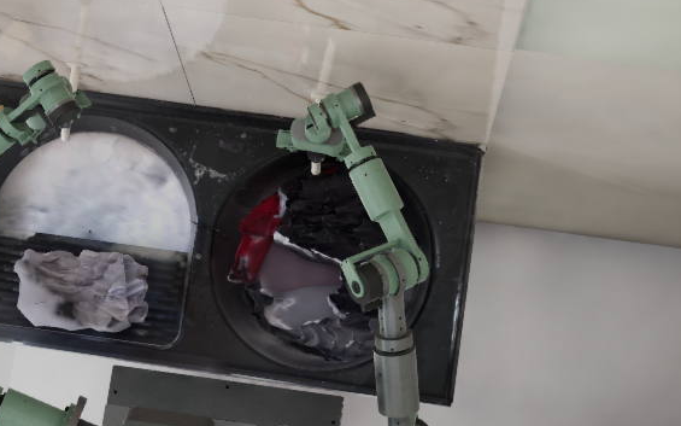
Query: Determine whether the crumpled pale grey garment near (97, 276) is positioned at a distance of less than 7 metres from the camera. Answer yes or no.
Result: Yes.
Query: Range to the red garment near (253, 247) (metres)? Leave out the unit.
Result: 4.13
Query: Tell me the distance from the camera to the point at (471, 233). In metres, please. Leave out the unit.
Result: 4.05
Query: So how far away from us is the point at (455, 344) in this picture (metres)? Leave out the unit.
Result: 4.01
Query: In this picture, how far from the camera is the point at (632, 116) (metres)? Leave out the unit.
Result: 3.71
Query: Need to know if the point at (359, 301) is further from the camera than the point at (293, 267). Answer yes or no.
Result: No.
